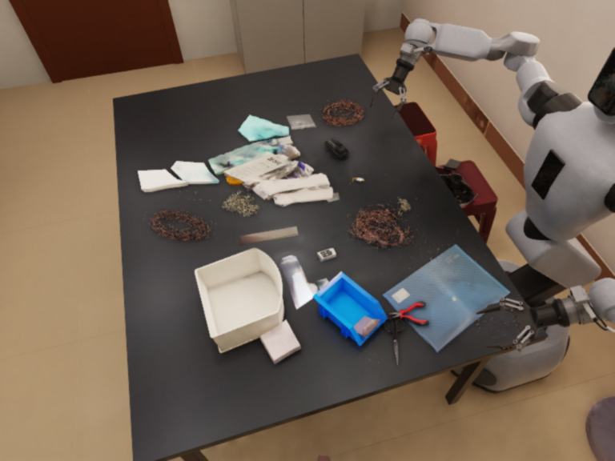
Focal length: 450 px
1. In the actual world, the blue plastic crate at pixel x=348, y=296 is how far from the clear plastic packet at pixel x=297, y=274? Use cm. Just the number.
18
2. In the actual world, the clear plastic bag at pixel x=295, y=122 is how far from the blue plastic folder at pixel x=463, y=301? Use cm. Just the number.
103
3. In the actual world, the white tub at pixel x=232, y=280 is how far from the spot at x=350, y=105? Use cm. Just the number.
101
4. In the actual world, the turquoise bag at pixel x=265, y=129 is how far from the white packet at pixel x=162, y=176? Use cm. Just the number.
48
